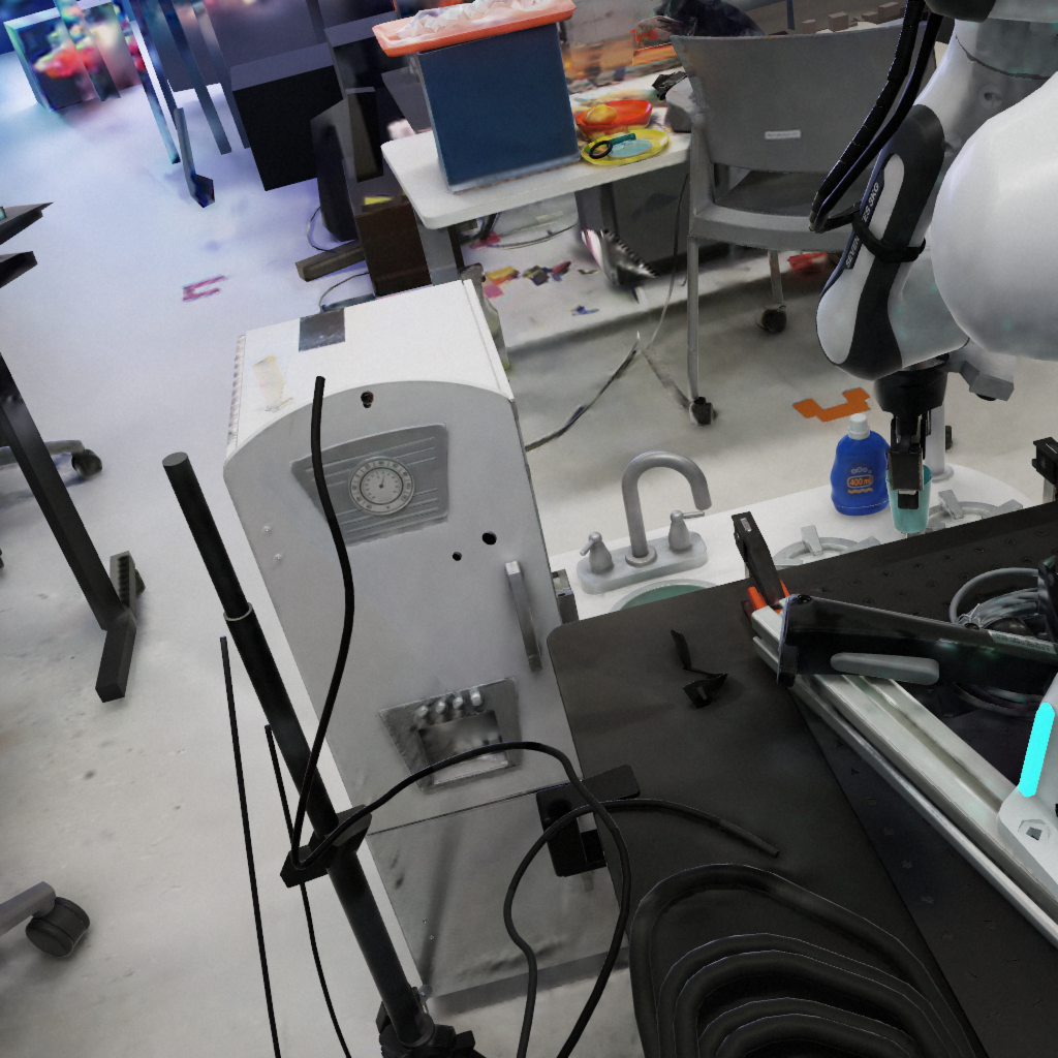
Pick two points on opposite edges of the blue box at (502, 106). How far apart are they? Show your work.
True size: about 27.5 cm
Edge pixels: (430, 122), (568, 92)
Size in the image = sqrt((568 - 430)^2 + (122 - 92)^2) = 141 px
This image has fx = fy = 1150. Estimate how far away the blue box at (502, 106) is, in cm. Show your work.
Distance from the camera = focal length * true size / size in the image = 1150 * 27.5 / 141 = 224.3 cm
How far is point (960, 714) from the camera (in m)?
0.77
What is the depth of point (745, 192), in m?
2.39
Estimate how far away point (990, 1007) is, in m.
0.60
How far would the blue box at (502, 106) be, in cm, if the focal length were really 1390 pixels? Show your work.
Distance from the camera = focal length * true size / size in the image = 1390 * 27.5 / 141 = 271.1 cm
